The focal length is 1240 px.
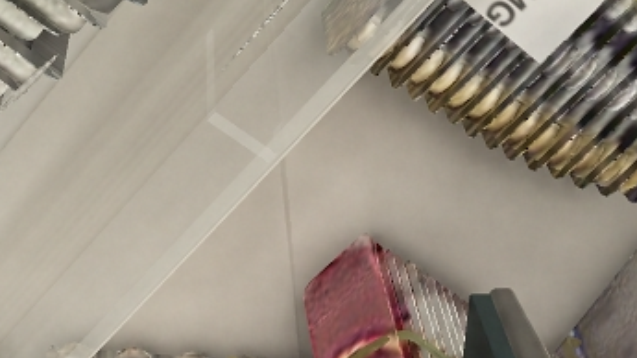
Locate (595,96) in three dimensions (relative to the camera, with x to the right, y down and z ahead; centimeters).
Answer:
(6.6, -2.0, 30.7)

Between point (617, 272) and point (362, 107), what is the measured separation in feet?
0.31

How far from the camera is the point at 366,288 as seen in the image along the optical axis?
0.34 m

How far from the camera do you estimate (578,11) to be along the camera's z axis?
0.29m

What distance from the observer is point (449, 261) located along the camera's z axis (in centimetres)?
36.7

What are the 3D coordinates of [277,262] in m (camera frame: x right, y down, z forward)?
(-0.012, 0.025, 0.363)

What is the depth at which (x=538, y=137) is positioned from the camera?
1.016 feet

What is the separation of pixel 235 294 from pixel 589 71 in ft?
0.41

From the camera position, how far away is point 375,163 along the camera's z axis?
1.144 feet

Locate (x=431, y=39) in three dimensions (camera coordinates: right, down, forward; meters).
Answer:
(0.026, -0.033, 0.299)

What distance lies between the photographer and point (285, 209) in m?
0.35

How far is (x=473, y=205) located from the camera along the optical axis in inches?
14.10

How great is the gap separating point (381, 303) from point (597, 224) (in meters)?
0.07

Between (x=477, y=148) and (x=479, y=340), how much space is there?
0.540 ft

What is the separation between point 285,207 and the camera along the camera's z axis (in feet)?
1.16

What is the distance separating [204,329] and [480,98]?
11.9 centimetres

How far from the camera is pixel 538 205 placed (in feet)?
1.18
